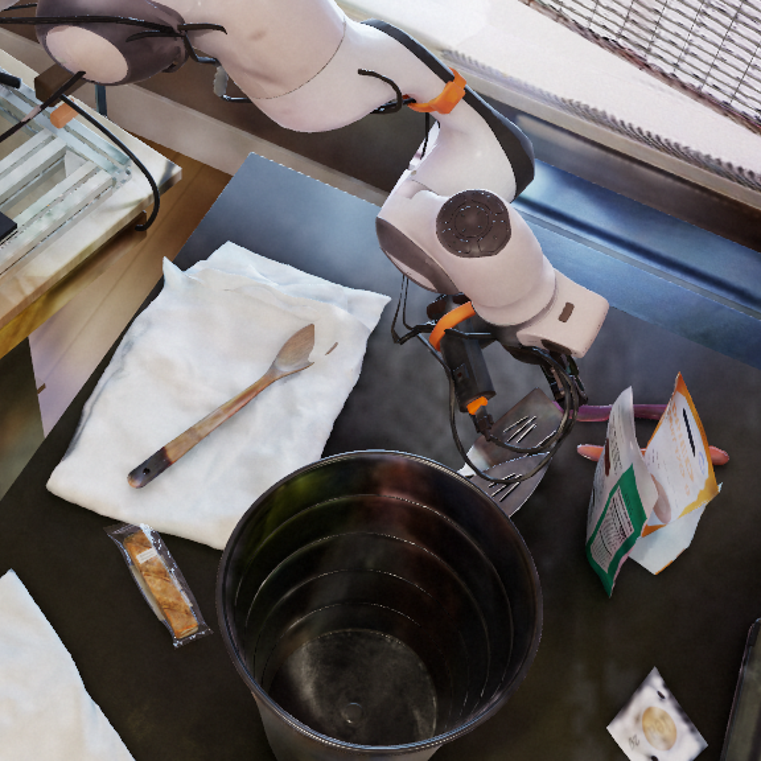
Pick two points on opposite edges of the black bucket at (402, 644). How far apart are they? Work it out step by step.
True size ≈ 27.7 cm
Edge pixels: (237, 670), (524, 542)
Apparent size = sqrt((524 - 237)^2 + (670 - 542)^2) = 314 px
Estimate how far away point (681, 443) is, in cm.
148.6
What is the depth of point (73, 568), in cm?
145.9
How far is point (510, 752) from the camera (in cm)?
141.8
